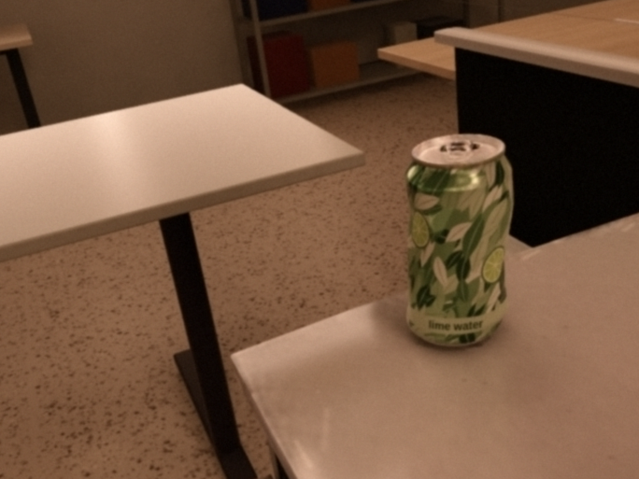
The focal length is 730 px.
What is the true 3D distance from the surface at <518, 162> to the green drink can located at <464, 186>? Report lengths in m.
about 1.06 meters
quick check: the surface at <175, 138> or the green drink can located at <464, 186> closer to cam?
the green drink can located at <464, 186>
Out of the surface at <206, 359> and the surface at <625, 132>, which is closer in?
the surface at <625, 132>
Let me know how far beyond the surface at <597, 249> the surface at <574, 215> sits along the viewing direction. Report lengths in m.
about 0.75 meters
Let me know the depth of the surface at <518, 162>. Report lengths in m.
about 1.40 meters
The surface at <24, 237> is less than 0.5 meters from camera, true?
no
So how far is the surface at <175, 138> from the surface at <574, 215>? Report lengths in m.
about 0.77 meters
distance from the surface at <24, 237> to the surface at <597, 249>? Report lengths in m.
about 0.82 meters
